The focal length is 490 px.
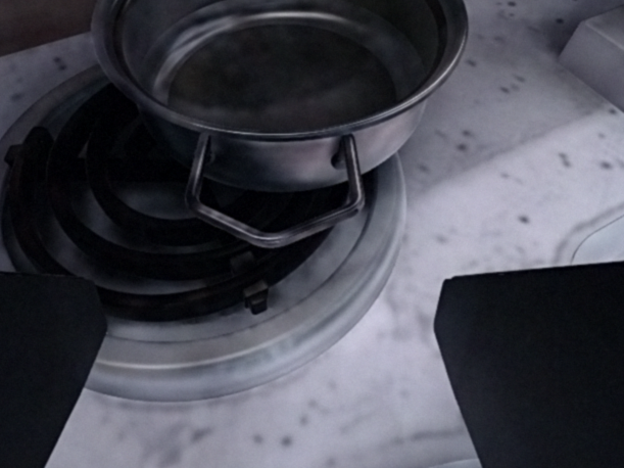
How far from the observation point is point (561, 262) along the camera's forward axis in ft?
0.488

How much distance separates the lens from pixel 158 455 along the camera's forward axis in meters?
0.115

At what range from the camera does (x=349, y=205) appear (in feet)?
0.334

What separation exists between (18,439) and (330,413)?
0.077 meters

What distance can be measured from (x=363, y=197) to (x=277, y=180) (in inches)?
1.16

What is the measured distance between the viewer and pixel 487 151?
173 mm

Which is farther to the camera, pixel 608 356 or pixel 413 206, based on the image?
pixel 413 206

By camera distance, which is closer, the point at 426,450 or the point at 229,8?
the point at 426,450

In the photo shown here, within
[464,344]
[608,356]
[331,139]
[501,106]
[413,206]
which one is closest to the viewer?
[608,356]

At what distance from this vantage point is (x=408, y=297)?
140mm

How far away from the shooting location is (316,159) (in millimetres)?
121

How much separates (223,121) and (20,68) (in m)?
0.103

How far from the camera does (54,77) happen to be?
0.621 ft

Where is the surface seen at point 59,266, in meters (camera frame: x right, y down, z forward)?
(-0.064, 0.008, 0.122)

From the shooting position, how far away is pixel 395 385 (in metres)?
0.126

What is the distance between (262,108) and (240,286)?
61 mm

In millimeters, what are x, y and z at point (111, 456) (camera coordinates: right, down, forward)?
(-48, 53, 115)

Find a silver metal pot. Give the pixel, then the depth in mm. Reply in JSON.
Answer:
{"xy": [278, 73], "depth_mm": 162}
